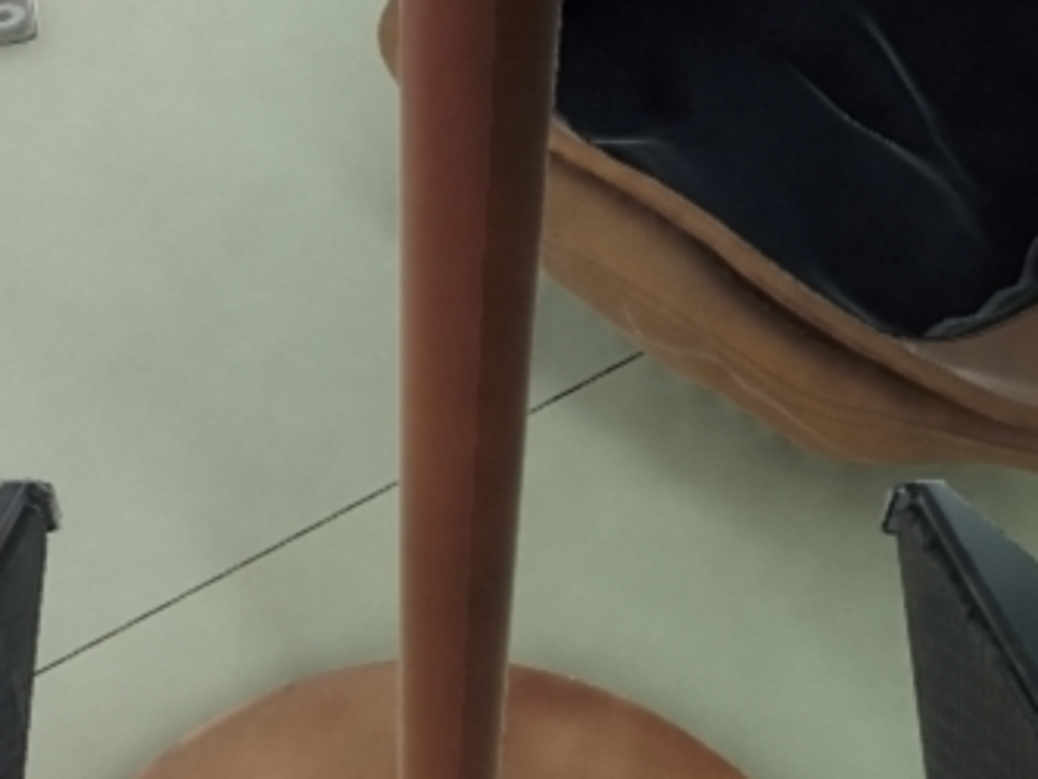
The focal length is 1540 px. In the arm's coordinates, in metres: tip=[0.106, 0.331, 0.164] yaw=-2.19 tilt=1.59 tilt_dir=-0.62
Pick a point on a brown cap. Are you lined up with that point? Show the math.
Brown cap: at (877, 238)
Where the gripper would land if lowered straight down: below the picture
Offset right in the picture ≈ 0.112 m
Offset up in the picture ≈ 0.227 m
Picture right, in the arm's axes = (cos(yaw), sin(yaw)) = (cos(-2.19), sin(-2.19)) = (-0.580, -0.814)
Picture up, in the arm's axes = (-sin(yaw), cos(yaw)) = (0.814, -0.580)
Move = offset right × picture right + offset up × picture up = 0.112 × (-0.580, -0.814) + 0.227 × (0.814, -0.580) = (0.120, -0.223) m
Goal = tip + move = (0.106, 0.331) + (0.120, -0.223) = (0.226, 0.108) m
Length of the move = √(0.120² + (-0.223)²) = 0.253 m
Lined up (within 0.02 m)? 0.253 ≥ 0.02, so no
